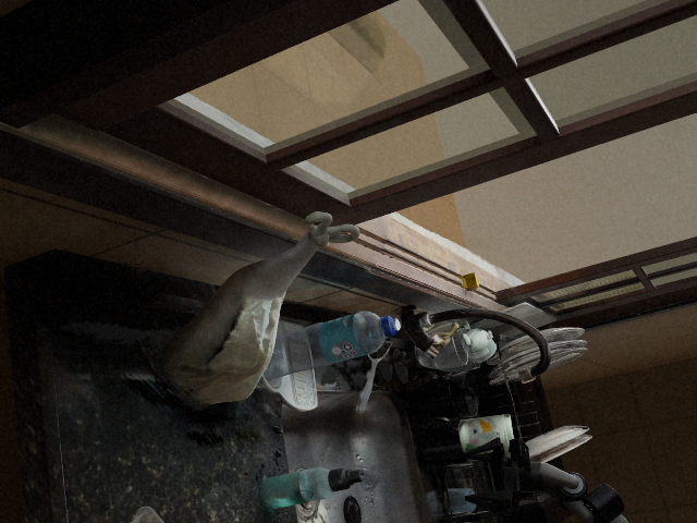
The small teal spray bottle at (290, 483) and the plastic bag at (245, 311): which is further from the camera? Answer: the small teal spray bottle
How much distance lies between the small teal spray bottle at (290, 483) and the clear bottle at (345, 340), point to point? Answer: 0.22 m
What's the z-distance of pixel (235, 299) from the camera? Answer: 0.98 m
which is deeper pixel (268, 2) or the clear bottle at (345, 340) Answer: the clear bottle at (345, 340)
